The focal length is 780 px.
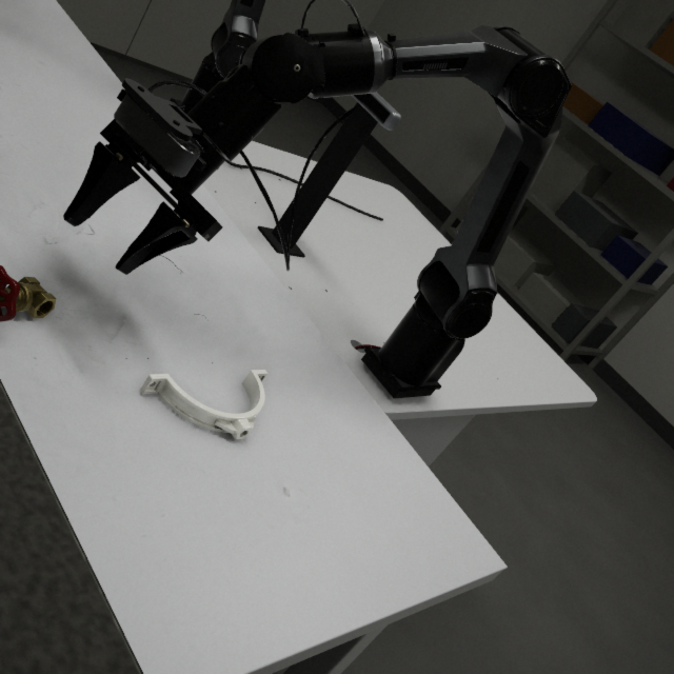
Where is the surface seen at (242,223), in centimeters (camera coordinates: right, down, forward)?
(-13.8, -16.6, 114.9)

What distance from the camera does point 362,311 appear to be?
3.801 ft

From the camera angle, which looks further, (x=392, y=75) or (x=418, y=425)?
(x=418, y=425)

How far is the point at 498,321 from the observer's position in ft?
4.912

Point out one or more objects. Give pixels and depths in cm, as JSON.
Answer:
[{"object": "brass gate valve", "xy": [40, 305], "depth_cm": 70.9}, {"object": "white pipe clamp", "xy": [234, 421], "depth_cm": 72.2}]

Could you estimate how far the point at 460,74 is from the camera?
2.484 feet

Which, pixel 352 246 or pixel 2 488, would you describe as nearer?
pixel 2 488

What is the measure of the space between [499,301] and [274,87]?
1003mm

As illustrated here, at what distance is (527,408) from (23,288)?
83.6 centimetres

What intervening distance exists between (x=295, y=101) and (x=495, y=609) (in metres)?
1.693

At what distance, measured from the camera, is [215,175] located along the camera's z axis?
1.232 m

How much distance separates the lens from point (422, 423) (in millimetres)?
1446

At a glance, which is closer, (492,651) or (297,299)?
(297,299)

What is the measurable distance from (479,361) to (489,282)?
0.375 meters

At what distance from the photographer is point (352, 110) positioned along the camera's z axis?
802 mm

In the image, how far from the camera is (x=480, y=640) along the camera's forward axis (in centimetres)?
191.6

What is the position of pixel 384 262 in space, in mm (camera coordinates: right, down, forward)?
(84, -131, 1379)

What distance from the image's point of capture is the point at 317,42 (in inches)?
27.61
